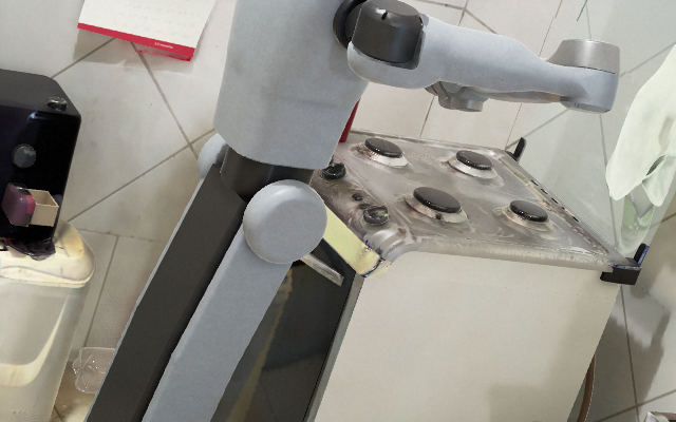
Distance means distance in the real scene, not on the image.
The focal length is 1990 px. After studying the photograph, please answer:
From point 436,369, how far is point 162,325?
56.0 cm

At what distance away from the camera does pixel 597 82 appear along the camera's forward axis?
123.79 inches

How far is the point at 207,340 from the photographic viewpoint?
3354 millimetres

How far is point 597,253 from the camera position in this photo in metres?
3.746

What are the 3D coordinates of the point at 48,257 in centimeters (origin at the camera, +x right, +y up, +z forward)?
(-59.6, -9.7, 408.9)

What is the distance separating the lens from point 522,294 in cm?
366.6

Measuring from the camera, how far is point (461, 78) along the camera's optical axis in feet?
10.177

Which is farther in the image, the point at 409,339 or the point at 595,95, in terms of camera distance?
the point at 409,339

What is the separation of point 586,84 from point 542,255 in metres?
0.569

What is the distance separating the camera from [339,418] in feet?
11.866

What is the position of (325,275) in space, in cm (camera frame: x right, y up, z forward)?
(-2.2, -11.7, 357.1)

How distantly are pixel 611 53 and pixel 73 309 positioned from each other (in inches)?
58.24

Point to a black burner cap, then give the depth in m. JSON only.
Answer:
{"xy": [397, 152], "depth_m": 3.830}

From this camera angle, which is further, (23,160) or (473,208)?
(23,160)

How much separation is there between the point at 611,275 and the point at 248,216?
0.809m

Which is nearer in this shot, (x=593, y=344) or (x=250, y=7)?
(x=250, y=7)

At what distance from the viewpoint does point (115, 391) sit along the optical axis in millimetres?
3475

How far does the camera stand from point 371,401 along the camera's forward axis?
142.92 inches
